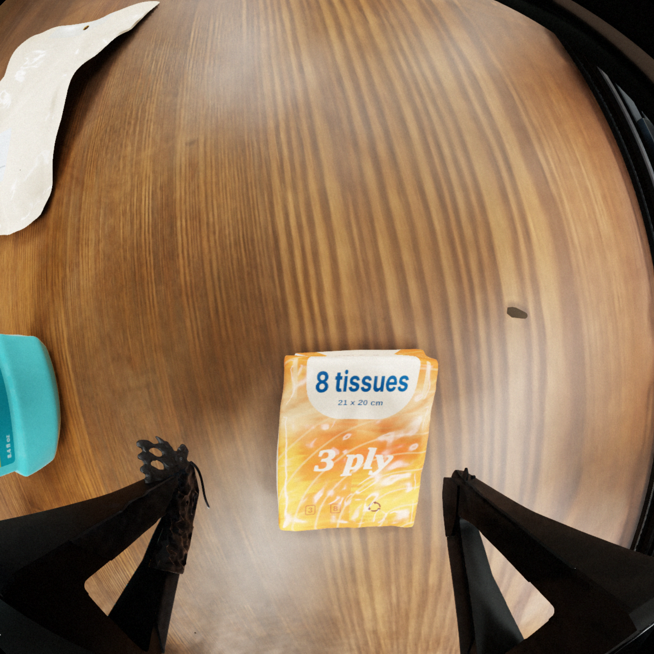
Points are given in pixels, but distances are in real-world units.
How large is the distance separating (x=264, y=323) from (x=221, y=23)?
0.200 metres

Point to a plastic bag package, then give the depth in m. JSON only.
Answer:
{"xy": [30, 139], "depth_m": 0.104}

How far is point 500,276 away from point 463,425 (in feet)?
0.226

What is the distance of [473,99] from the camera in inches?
4.96

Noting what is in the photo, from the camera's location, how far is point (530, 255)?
0.126 metres

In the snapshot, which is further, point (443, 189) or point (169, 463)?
point (443, 189)

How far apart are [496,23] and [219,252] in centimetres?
24.5

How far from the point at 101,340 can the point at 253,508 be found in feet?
0.366

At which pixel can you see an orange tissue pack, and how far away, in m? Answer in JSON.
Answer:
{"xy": [341, 411], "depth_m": 0.106}

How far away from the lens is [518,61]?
125 mm

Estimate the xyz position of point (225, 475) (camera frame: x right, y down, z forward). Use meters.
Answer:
(-0.047, 0.068, 0.130)

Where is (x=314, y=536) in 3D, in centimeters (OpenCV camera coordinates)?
(-0.6, 10.1, 12.9)

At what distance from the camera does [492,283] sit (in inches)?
4.99

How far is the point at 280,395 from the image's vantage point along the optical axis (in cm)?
12.9

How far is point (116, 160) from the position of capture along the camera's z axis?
131mm

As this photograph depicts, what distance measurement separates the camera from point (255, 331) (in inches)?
5.08

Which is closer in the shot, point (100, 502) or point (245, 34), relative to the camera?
point (100, 502)

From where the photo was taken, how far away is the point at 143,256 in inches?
5.12

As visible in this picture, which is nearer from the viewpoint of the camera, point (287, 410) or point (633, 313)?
point (287, 410)
